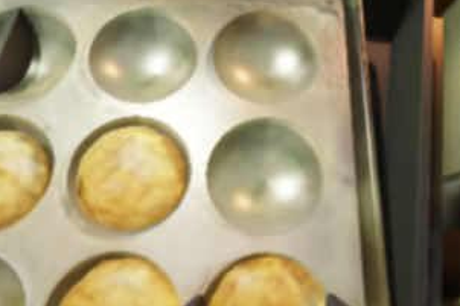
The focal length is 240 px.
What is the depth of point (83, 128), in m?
0.130
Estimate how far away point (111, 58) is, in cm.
14.9
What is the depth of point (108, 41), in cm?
14.7
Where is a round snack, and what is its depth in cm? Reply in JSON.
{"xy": [127, 165], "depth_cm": 12.2}
